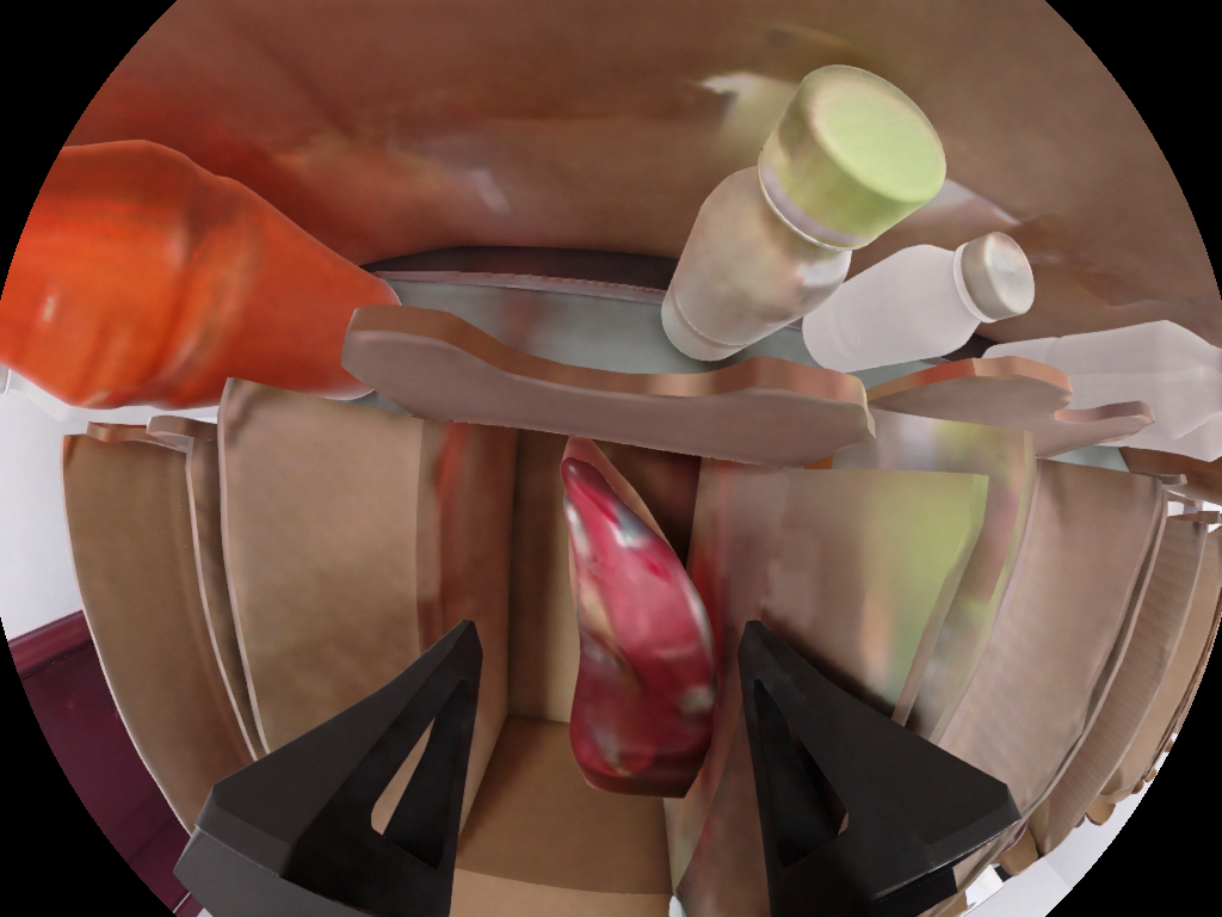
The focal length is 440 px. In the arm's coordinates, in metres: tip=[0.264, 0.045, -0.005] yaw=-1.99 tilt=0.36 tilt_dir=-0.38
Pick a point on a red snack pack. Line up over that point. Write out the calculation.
Red snack pack: pixel (654, 738)
Going straight down, the gripper lands at: (611, 584)
Error right in the picture ≈ 0.017 m
Error up in the picture ≈ -0.068 m
Picture right, in the arm's axes = (cos(yaw), sin(yaw)) = (cos(-1.99), sin(-1.99)) = (-0.407, -0.913)
Picture up, in the arm's axes = (-sin(yaw), cos(yaw)) = (0.913, -0.407)
Move = error right × picture right + error up × picture up = 0.017 × (-0.407, -0.913) + (-0.068) × (0.913, -0.407) = (-0.069, 0.012) m
Goal = tip + move = (0.264, 0.045) + (-0.069, 0.012) = (0.195, 0.057) m
Length of the move = √((-0.069)² + 0.012²) = 0.070 m
Already lined up (within 0.02 m)? 0.070 ≥ 0.02, so no
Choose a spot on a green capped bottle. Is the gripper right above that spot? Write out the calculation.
Green capped bottle: pixel (748, 269)
Going straight down, the gripper lands at: (611, 584)
Error right in the picture ≈ 0.038 m
Error up in the picture ≈ 0.099 m
Picture right, in the arm's axes = (cos(yaw), sin(yaw)) = (cos(-1.99), sin(-1.99)) = (-0.407, -0.913)
Picture up, in the arm's axes = (-sin(yaw), cos(yaw)) = (0.913, -0.407)
Move = error right × picture right + error up × picture up = 0.038 × (-0.407, -0.913) + 0.099 × (0.913, -0.407) = (0.075, -0.075) m
Goal = tip + move = (0.264, 0.045) + (0.075, -0.075) = (0.339, -0.030) m
Length of the move = √(0.075² + (-0.075)²) = 0.106 m
Lined up (within 0.02 m)? 0.106 ≥ 0.02, so no
